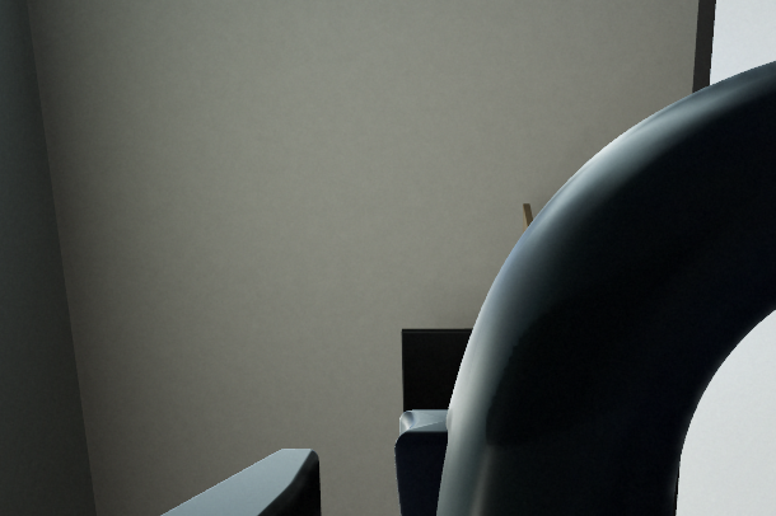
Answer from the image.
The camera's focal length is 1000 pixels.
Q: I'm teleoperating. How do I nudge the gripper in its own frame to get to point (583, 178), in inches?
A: To get to point (583, 178): 0.1 inches to the right, 1.3 inches up and 0.8 inches forward.
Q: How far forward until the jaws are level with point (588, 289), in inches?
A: Point (588, 289) is 0.2 inches ahead.
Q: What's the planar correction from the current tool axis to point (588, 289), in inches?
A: Shift 0.1 inches to the right and 0.9 inches up.
